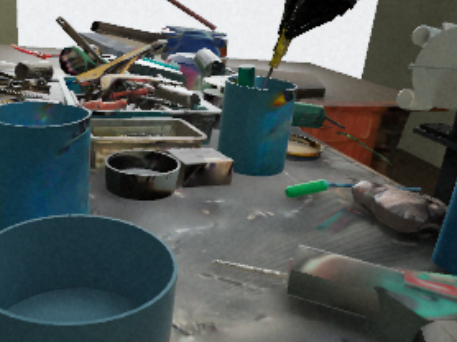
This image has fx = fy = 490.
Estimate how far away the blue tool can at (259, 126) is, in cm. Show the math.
Physical span: about 10.3 cm
Edge pixels: (220, 120), (289, 131)
Apparent span = sqrt((289 - 220)^2 + (131 - 120)^2) = 70 px
Distance from the camera = focal length * physical span / apparent span = 490 * 10.3 / 70 = 72.1 cm
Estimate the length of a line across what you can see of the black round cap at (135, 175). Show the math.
Physical span: about 9.4 cm
Edge pixels: (105, 175), (179, 175)
Apparent span = 179 - 105 = 74 px
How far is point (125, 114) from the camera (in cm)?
77.8
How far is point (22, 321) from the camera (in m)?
0.207
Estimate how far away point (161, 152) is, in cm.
71.1
